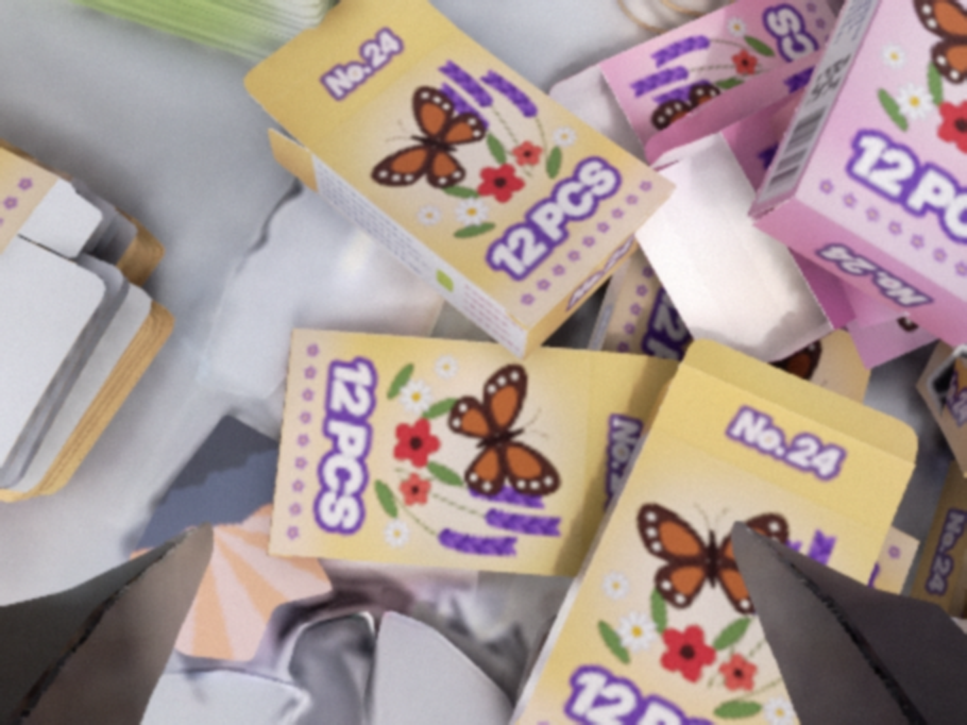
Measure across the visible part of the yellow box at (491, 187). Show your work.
True size ≈ 12.3 cm
Opposite edges: (298, 35), (606, 279)
Size in the image = √((606 − 298)² + (279 − 35)²) = 393 px
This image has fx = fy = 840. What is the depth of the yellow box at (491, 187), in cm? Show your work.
Depth = focal length × true size / size in the image = 840 × 12.3 / 393 = 26.3 cm
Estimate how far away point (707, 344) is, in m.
0.233
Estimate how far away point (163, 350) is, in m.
0.260
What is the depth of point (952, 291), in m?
0.200
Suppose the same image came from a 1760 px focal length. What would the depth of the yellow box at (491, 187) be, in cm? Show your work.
Depth = focal length × true size / size in the image = 1760 × 12.3 / 393 = 55.1 cm
